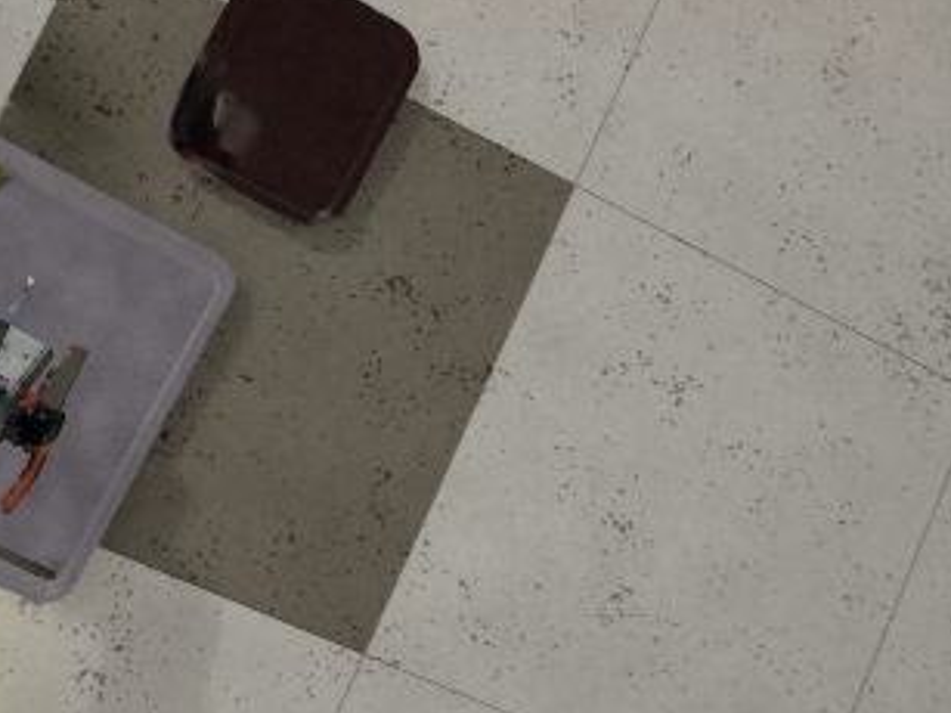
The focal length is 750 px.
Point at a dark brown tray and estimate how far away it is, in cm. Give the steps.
Position in the image: (320, 88)
Endpoints: (204, 43), (381, 139)
Size in pixels = √((381 - 204)² + (139 - 43)²) = 201 px
Actual size ≈ 20.7 cm
Distance = focal length × actual size / size in pixels = 750 × 20.7 / 201 = 77.2 cm
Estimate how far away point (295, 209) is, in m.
0.803
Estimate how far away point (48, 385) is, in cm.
77.4
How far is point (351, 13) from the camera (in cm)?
81.9
